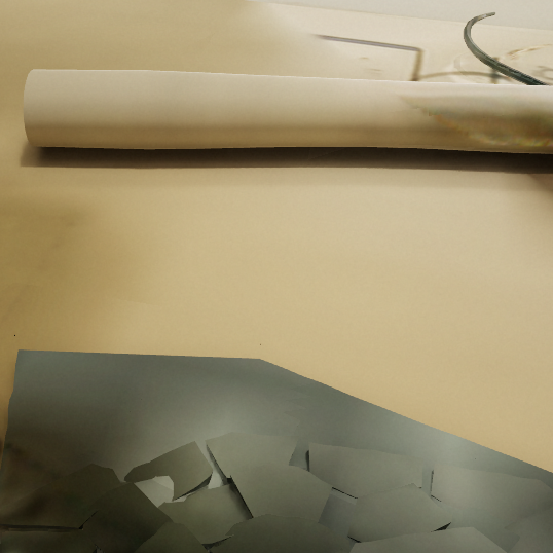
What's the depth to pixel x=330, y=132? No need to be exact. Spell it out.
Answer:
twenty-four centimetres
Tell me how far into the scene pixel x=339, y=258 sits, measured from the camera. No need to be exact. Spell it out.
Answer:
twenty centimetres
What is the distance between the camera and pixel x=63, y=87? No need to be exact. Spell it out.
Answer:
twenty-three centimetres
